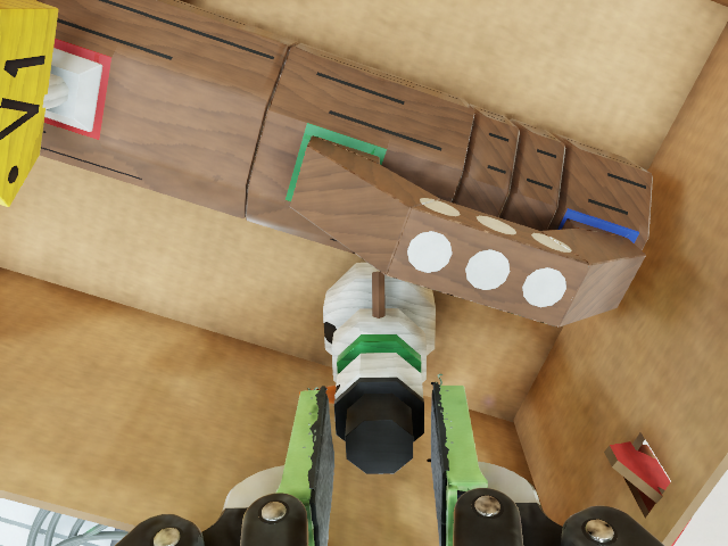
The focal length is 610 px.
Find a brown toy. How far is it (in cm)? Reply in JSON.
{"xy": [346, 205], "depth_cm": 13.5}
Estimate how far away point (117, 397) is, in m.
0.185
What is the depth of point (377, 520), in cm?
17.5
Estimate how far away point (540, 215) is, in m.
0.161
